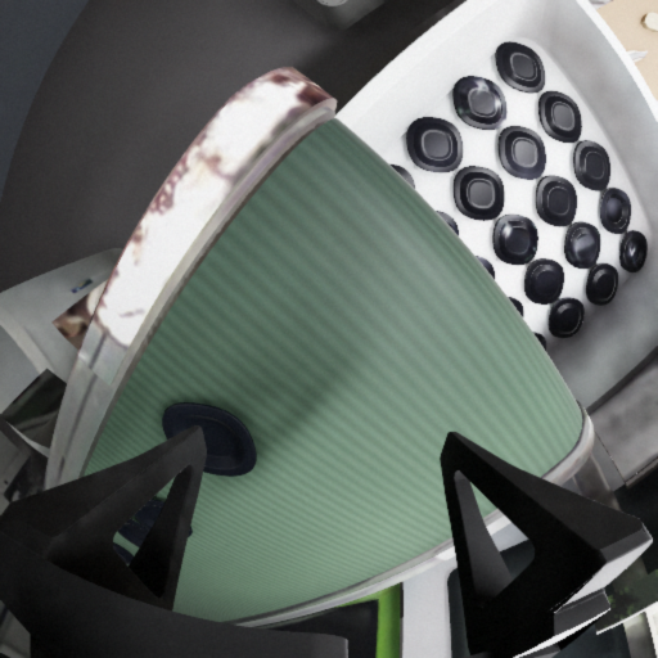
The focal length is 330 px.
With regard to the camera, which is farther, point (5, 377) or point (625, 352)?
point (5, 377)

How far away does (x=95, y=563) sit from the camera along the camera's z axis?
4.3cm

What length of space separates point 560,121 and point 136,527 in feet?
2.104

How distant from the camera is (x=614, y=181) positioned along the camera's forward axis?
280 mm

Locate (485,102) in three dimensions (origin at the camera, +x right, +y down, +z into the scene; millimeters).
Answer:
(167, -242, 261)

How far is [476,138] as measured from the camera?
294mm

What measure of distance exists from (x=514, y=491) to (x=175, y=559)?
10.1 cm

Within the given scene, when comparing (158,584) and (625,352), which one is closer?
(158,584)

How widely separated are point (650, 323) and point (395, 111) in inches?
16.81

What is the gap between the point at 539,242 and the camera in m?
0.340

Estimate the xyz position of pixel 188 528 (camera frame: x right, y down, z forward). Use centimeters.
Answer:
(-4.8, 6.9, 9.0)

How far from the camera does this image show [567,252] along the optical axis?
329 mm

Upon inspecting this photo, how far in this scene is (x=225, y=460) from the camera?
0.202 m

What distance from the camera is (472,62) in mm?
238

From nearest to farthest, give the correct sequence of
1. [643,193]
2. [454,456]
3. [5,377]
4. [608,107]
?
[454,456], [608,107], [643,193], [5,377]

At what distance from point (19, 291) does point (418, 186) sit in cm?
110.3

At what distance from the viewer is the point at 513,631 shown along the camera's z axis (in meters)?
0.046
